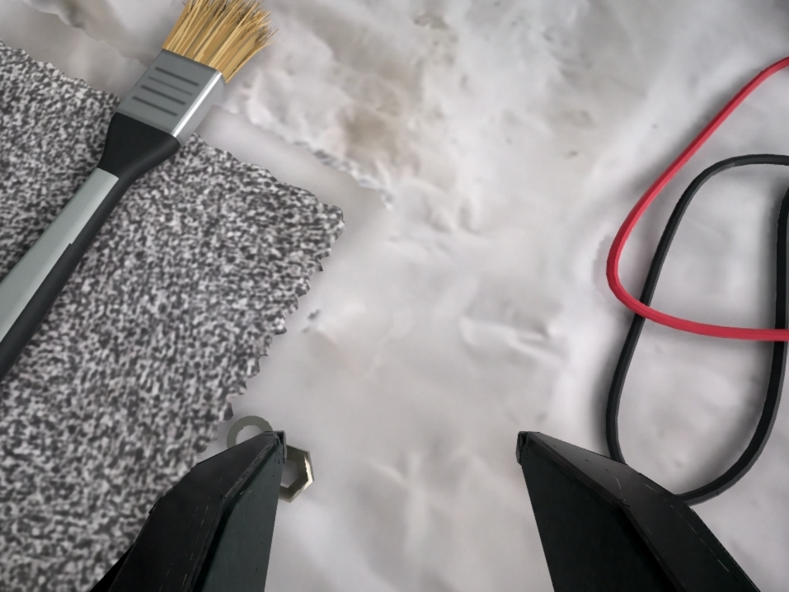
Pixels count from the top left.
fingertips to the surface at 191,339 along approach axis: 58 mm
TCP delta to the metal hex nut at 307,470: left by 22 mm, down by 36 mm, forward by 34 mm
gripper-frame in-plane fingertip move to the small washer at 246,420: left by 40 mm, down by 28 mm
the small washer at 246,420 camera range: 135 mm
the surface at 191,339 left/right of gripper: left
